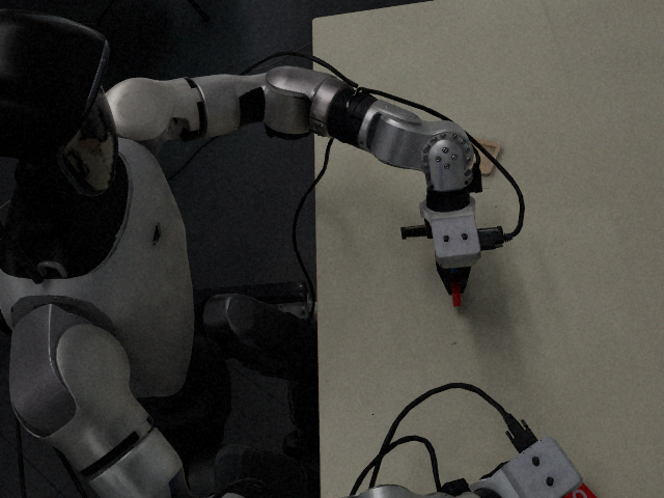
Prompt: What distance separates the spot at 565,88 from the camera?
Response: 105.3 cm

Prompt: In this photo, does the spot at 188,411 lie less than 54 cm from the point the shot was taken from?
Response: no

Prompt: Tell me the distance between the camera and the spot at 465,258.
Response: 72.5 cm

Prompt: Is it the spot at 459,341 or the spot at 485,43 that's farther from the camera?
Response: the spot at 485,43

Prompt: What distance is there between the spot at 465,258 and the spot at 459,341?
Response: 15.8 cm

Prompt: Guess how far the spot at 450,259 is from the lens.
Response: 72.6 cm

